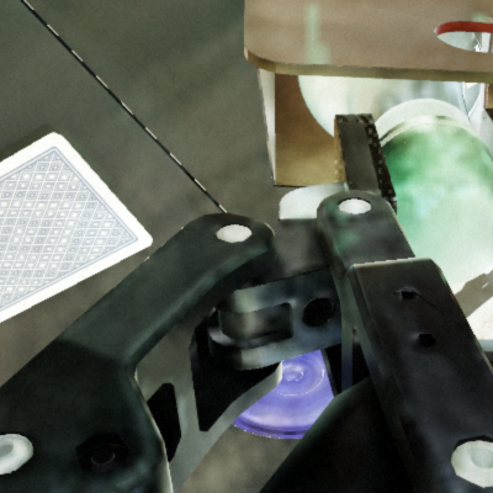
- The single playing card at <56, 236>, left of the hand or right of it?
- Left
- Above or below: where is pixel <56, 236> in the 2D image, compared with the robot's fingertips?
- Below
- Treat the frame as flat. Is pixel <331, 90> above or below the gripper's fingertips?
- Above
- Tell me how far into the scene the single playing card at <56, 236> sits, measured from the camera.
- Around 35.1 centimetres
